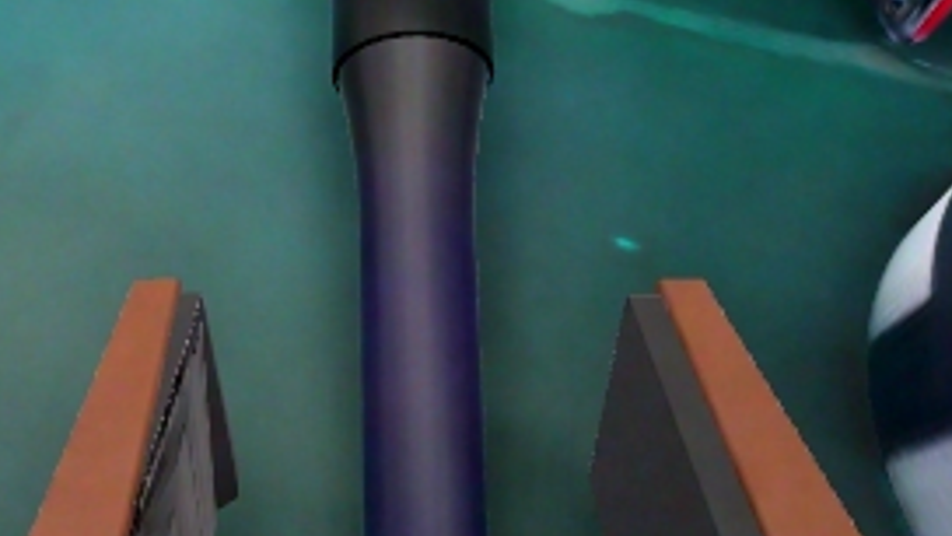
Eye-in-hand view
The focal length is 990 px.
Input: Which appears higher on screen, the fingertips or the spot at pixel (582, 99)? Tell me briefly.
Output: In the shot, the spot at pixel (582, 99) appears higher than the fingertips.
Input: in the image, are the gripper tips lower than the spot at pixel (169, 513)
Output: No.
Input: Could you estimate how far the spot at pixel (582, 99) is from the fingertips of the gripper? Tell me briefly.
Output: Distance from the claw tips to the spot at pixel (582, 99) is estimated at 62mm.
